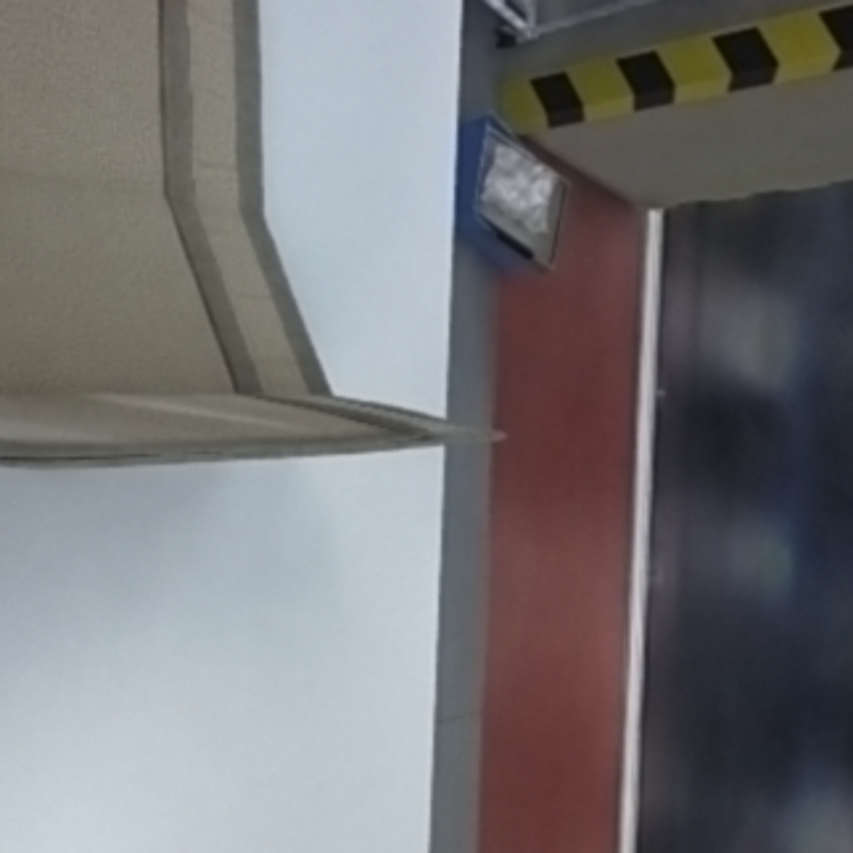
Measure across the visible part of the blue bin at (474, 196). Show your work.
Actual size ≈ 19.7 cm
Edges: (470, 237), (540, 161)
Apparent size = √((540 - 470)² + (237 - 161)²) = 103 px
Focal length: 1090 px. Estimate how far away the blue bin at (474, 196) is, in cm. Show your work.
Distance from the camera = focal length × actual size / apparent size = 1090 × 19.7 / 103 = 208.5 cm
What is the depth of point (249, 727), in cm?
48.2
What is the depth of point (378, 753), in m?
0.57
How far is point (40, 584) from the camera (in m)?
0.39
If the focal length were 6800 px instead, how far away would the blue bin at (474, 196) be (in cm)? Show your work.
Distance from the camera = focal length × actual size / apparent size = 6800 × 19.7 / 103 = 1300.6 cm
